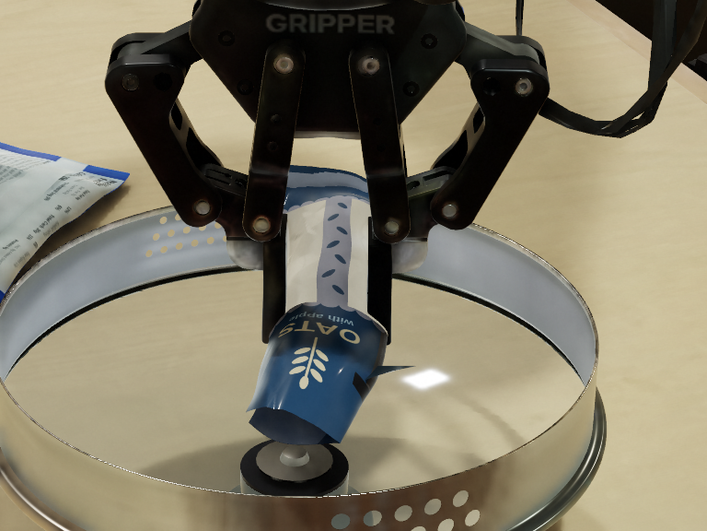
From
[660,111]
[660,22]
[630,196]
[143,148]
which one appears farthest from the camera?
[660,111]

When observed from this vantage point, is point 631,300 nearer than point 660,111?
Yes

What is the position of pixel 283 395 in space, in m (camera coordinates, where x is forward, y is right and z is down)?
(0.673, -0.021, 0.039)

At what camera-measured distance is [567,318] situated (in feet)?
2.559

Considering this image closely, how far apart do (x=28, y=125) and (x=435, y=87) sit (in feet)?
0.661

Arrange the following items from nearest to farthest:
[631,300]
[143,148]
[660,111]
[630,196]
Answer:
[143,148]
[631,300]
[630,196]
[660,111]

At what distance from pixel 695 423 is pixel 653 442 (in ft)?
0.072

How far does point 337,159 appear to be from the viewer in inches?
41.26

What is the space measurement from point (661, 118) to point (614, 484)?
1.059ft

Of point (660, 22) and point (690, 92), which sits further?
point (690, 92)

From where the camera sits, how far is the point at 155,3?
3.984ft

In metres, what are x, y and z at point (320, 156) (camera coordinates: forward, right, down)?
(1.051, -0.015, -0.050)

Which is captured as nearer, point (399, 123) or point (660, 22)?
point (660, 22)

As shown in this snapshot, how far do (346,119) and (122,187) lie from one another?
0.339 metres

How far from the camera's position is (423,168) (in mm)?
1042

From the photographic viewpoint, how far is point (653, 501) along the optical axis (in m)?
0.806

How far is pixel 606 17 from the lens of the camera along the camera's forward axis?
1209 millimetres

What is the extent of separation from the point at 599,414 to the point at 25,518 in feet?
0.663

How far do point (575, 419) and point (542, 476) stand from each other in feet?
0.074

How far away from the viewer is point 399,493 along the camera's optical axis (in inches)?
26.05

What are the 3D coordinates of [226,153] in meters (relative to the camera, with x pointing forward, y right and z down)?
(1.052, -0.059, -0.052)

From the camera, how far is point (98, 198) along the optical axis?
0.990 m

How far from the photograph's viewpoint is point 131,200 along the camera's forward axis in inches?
39.65
